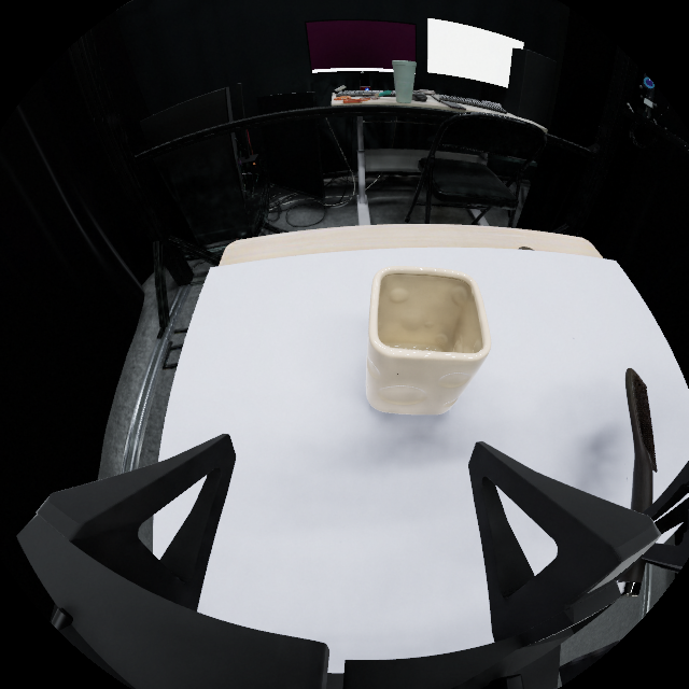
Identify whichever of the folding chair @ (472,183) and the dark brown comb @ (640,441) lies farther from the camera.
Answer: the folding chair
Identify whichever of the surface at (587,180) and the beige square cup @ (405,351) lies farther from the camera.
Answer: the surface at (587,180)
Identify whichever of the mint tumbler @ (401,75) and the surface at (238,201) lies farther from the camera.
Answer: the surface at (238,201)
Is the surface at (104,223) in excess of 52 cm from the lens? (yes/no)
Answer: yes
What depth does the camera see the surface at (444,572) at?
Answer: approximately 17.0 cm
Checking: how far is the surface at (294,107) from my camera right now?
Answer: approximately 122.2 cm
